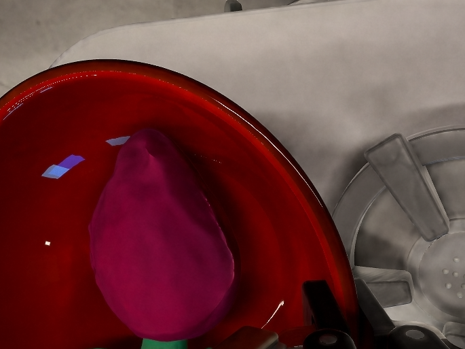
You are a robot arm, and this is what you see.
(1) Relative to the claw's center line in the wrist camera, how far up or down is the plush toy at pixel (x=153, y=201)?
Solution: up: 3.1 centimetres
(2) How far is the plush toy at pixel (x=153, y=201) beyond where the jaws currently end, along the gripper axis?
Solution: 1.9 centimetres
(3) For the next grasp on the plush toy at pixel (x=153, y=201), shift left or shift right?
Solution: left
